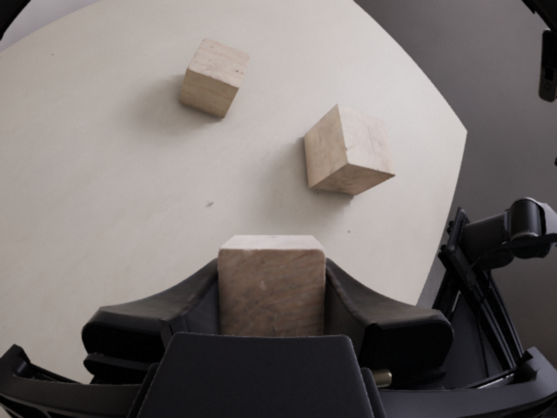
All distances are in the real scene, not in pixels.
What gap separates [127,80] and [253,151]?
0.609 ft

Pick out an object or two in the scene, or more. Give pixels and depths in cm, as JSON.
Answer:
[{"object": "wooden cube", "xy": [352, 169], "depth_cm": 29.2}]

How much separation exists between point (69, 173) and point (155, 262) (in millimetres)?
131

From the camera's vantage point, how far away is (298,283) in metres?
0.095

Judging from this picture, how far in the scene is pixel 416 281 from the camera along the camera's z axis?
0.391 metres

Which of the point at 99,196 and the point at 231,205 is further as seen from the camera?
the point at 231,205

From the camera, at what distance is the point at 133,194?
253 mm

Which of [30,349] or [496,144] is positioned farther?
[496,144]

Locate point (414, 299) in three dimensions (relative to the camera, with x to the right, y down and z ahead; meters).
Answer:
(0.212, 0.140, 0.379)

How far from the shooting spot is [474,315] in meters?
0.473

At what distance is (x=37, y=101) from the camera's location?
0.221 m

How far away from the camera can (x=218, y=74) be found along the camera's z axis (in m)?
0.264

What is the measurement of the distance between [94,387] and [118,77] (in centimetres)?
35.1

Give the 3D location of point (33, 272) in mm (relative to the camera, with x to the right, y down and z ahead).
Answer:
(-233, 60, 185)

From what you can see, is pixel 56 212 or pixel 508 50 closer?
pixel 56 212

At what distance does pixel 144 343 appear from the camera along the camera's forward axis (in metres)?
0.049

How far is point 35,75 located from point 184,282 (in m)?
0.362

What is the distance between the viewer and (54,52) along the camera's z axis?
0.790ft
